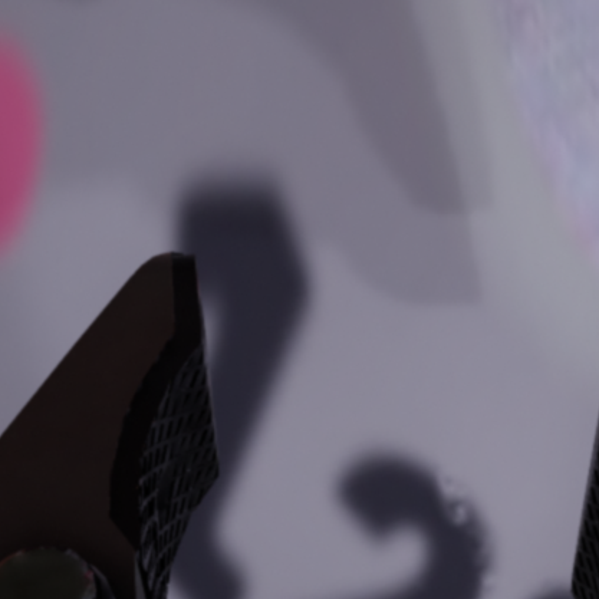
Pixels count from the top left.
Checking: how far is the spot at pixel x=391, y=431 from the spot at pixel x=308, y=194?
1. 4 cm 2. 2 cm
1. 4 cm

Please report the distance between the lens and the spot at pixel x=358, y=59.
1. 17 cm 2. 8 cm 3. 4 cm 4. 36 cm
1. 17 cm

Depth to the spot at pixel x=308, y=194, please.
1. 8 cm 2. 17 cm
2. 17 cm

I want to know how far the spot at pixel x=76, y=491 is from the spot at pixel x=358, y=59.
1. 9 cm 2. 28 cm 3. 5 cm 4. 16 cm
1. 9 cm

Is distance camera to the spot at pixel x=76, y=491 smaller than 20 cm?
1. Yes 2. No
1. Yes

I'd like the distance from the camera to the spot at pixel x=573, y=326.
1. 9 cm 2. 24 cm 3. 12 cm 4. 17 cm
4. 17 cm

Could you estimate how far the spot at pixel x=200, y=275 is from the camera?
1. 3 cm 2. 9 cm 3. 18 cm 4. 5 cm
3. 18 cm

